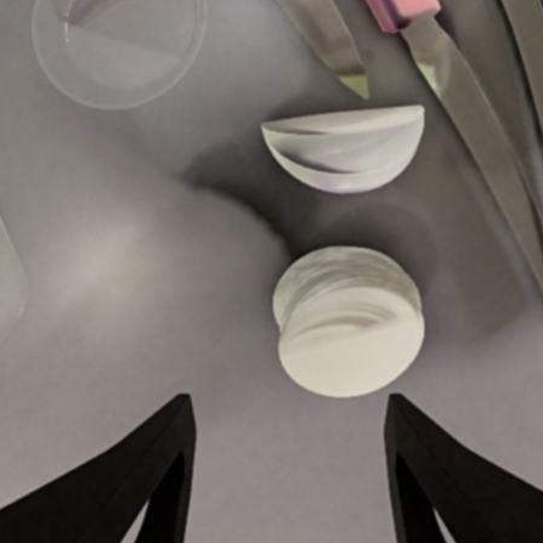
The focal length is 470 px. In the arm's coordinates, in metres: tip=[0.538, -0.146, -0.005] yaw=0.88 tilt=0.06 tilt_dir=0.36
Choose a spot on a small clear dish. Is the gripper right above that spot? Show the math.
Small clear dish: at (114, 16)
Spot straight below the gripper: (279, 266)
Offset right in the picture ≈ -0.055 m
Offset up in the picture ≈ 0.098 m
Picture right, in the arm's axes = (cos(yaw), sin(yaw)) = (cos(0.88), sin(0.88)) = (0.637, 0.771)
Picture up, in the arm's axes = (-sin(yaw), cos(yaw)) = (-0.771, 0.637)
Move = offset right × picture right + offset up × picture up = -0.055 × (0.637, 0.771) + 0.098 × (-0.771, 0.637) = (-0.111, 0.020) m
Target = tip + move = (0.538, -0.146) + (-0.111, 0.020) = (0.427, -0.126) m
Distance to move = √((-0.111)² + 0.020²) = 0.113 m
Lined up (within 0.02 m)? 0.113 ≥ 0.02, so no
